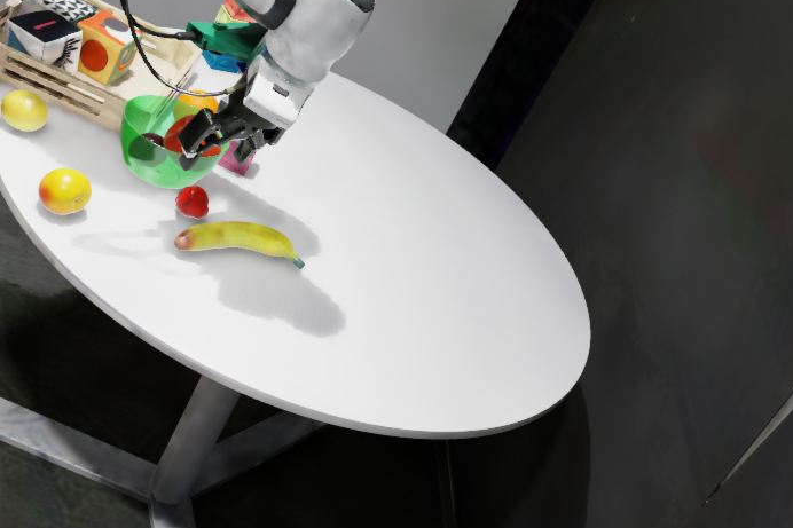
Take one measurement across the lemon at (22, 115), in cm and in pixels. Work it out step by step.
Actual span ≈ 5.3 cm
Edge pixels: (18, 129), (30, 91)
Span in the image = sqrt((30 - 18)^2 + (129 - 91)^2) = 40 px
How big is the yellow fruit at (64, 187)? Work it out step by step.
Actual span ≈ 5.7 cm
Edge pixels: (64, 168), (64, 215)
Span in the image = 215 - 168 = 47 px
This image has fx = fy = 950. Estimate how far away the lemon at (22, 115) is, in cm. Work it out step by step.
Depth = focal length * actual span / span in the image = 950 * 5.3 / 40 = 125.9 cm
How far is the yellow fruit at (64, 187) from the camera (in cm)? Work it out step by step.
Depth = focal length * actual span / span in the image = 950 * 5.7 / 47 = 115.2 cm
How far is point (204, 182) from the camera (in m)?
1.400
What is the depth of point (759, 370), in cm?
136.6
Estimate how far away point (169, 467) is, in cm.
175.2
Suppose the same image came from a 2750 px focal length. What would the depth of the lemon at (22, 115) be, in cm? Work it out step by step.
Depth = focal length * actual span / span in the image = 2750 * 5.3 / 40 = 364.4 cm
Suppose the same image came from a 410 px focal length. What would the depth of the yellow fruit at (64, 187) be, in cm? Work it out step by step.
Depth = focal length * actual span / span in the image = 410 * 5.7 / 47 = 49.7 cm
